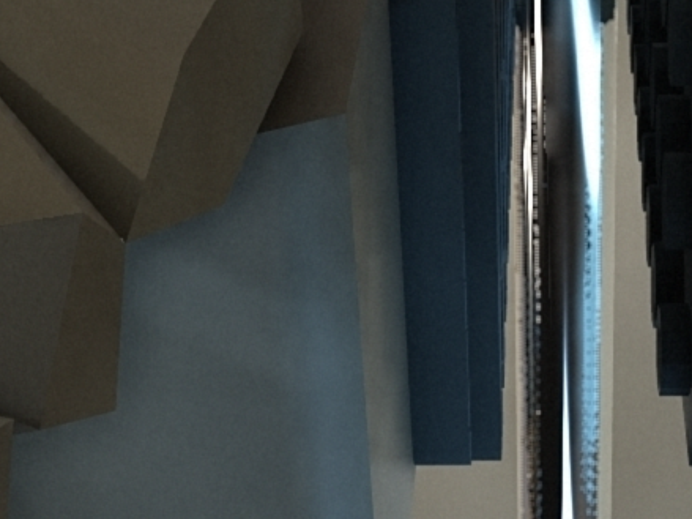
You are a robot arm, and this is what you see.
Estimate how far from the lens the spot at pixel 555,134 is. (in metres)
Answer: Approximately 0.092 m.
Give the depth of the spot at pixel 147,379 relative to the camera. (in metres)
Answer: Estimated at 0.045 m.
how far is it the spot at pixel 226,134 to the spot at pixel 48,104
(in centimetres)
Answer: Roughly 0.4 cm.
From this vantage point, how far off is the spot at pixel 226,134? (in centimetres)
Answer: 3.7 cm from the camera.
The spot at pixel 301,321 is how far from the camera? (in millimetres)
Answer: Looks like 44 mm.
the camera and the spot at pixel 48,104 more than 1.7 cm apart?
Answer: Yes
